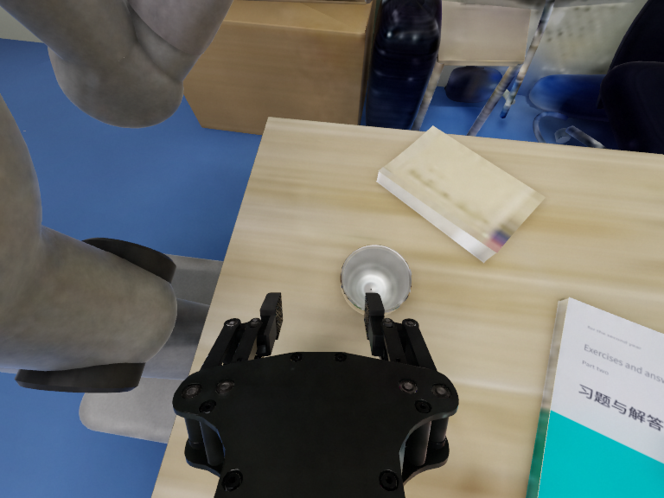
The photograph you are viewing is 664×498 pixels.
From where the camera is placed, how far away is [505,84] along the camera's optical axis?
3.655ft

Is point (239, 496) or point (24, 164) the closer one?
point (239, 496)

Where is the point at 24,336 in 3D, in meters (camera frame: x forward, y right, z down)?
(0.208, -0.219, 0.063)

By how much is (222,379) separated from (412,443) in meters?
0.065

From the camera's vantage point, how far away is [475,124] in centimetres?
129.2

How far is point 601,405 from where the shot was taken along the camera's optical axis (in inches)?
12.04

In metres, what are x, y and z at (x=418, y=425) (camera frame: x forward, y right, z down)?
(0.084, 0.025, 0.051)

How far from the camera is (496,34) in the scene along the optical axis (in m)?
1.098

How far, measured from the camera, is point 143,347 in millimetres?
308

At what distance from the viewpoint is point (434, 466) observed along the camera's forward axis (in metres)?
0.094

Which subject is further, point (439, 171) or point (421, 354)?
point (439, 171)

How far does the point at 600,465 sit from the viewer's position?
0.286m

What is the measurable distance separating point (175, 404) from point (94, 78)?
0.367 m

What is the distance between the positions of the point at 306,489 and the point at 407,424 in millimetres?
32

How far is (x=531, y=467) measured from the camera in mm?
299

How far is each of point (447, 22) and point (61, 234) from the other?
140.9cm

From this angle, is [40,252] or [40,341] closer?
[40,252]

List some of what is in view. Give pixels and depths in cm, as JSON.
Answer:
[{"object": "small bowl", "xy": [368, 270], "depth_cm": 37.3}, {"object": "cream book", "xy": [416, 179], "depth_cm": 41.4}]
